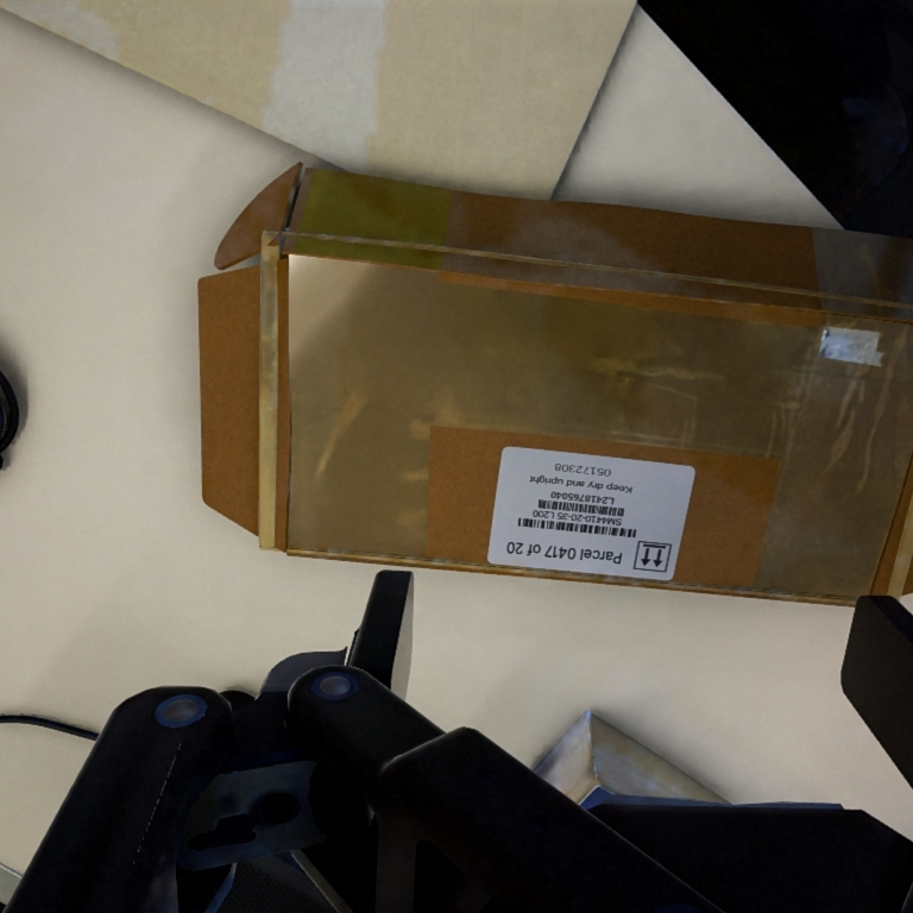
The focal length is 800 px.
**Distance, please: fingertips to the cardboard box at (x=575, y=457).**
0.140 meters

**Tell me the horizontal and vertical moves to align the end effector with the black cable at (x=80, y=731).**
left 0.231 meters, down 0.166 meters

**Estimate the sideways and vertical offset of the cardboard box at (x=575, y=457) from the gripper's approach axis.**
right 0.004 meters, down 0.013 meters

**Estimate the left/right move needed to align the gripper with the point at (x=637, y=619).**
right 0.040 meters

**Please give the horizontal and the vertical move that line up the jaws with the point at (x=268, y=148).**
left 0.113 meters, up 0.100 meters

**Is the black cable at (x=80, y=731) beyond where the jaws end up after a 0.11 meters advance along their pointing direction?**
yes

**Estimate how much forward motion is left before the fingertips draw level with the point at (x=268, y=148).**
0.189 meters

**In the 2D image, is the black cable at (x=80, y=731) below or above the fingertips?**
below

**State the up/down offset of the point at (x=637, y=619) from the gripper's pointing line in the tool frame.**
down 0.111 meters

